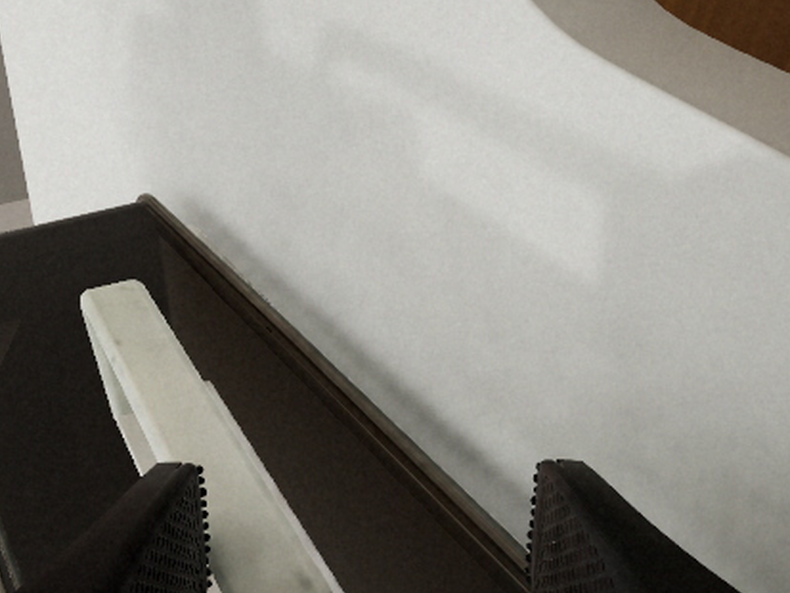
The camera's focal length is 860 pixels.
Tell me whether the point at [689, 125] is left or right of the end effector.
right
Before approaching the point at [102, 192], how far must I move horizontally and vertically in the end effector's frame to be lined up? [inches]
left: 4.5in, then down: 1.4in
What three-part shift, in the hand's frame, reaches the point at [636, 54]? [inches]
right: 1.6in, then up: 2.1in, then forward: 1.5in
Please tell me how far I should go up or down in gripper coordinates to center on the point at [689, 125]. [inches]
up: 1.8in
